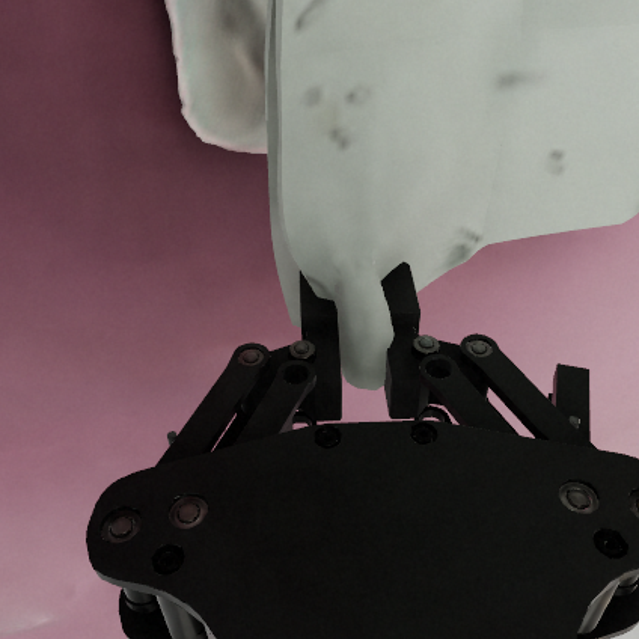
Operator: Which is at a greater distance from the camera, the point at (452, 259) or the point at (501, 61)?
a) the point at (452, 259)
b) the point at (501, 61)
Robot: a)
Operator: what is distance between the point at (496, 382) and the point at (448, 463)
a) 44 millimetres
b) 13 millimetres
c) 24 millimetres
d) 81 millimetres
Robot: c)
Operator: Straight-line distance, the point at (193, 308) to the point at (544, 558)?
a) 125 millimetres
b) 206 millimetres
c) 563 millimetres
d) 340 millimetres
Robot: b)
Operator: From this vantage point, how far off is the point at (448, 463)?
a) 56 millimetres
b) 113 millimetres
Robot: b)
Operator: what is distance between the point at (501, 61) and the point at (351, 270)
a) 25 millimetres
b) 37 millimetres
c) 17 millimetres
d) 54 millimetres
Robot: d)
